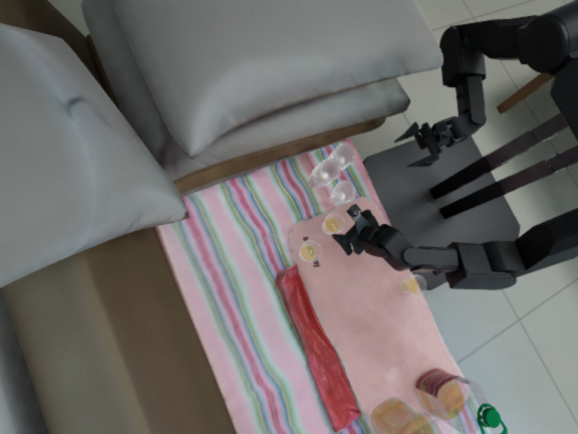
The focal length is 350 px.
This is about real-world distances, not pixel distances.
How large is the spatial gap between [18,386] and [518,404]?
6.140ft

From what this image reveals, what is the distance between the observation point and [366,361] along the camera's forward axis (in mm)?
1050

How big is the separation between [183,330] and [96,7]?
81.9 centimetres

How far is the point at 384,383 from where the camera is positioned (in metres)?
1.040

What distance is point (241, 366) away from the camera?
0.998 metres

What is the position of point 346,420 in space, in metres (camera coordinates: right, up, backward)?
(0.168, -0.583, -0.983)

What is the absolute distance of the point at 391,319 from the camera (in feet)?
3.589

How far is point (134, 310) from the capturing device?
2.531ft

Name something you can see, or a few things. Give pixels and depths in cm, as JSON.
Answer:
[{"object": "red plastic bag", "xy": [293, 284], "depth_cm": 104.8}]

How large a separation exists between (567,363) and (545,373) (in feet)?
0.479

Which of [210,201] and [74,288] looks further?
[210,201]

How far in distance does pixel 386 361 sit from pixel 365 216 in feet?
1.528

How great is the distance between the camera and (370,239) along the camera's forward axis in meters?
0.885

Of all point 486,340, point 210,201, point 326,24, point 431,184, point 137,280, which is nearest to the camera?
point 326,24

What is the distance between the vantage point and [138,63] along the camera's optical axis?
72.6 centimetres

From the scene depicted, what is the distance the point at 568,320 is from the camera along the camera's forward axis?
1.678 m

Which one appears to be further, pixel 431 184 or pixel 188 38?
pixel 431 184

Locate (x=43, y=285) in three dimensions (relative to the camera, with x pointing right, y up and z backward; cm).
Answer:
(-44.0, -12.4, -66.1)
